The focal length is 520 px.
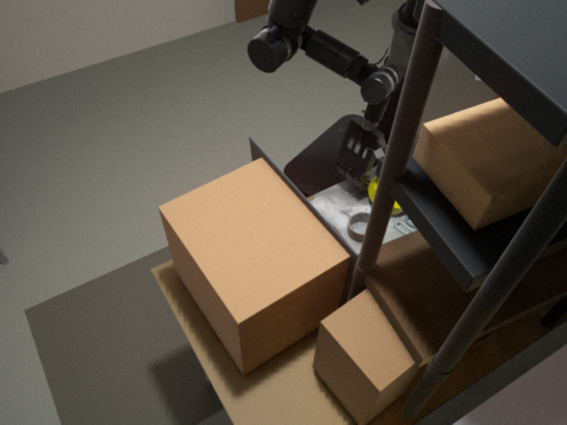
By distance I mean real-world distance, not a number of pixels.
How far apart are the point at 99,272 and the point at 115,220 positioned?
11.44 inches

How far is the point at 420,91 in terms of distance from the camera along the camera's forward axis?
734 millimetres

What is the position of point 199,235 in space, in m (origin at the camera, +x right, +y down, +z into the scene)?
(-0.194, 0.054, 1.197)

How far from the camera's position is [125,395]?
199.4 centimetres

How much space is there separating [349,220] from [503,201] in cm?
78.3

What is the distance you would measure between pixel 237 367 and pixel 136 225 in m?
1.35

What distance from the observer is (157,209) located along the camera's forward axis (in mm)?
2548

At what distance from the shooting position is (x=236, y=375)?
1303 mm

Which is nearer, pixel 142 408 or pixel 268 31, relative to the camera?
pixel 268 31

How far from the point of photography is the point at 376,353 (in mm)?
1069

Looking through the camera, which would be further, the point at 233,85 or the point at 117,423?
the point at 233,85

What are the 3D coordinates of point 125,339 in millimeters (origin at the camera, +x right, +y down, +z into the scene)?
(-656, 524, 2135)

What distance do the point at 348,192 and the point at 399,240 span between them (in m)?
0.51

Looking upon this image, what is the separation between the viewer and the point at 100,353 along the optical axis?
6.876 feet

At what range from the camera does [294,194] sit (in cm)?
127.9

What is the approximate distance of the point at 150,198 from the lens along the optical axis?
101.96 inches

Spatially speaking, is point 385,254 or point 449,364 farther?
point 385,254
